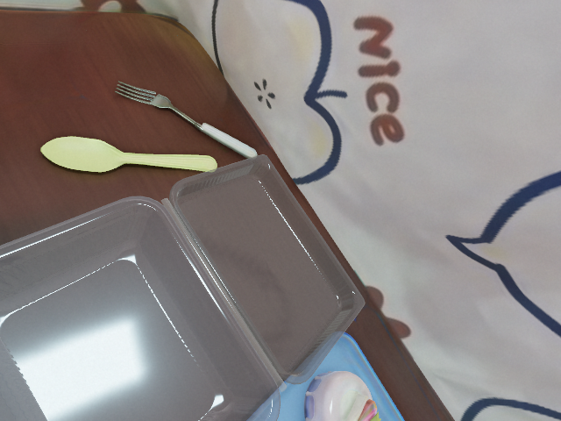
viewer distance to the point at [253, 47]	0.355 meters
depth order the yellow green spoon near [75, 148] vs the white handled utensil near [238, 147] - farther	The white handled utensil
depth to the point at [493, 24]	0.193 meters
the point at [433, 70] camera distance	0.226 meters
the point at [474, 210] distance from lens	0.262 meters
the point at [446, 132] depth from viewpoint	0.242 meters
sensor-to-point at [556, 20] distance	0.174 meters
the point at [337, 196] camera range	0.384 meters
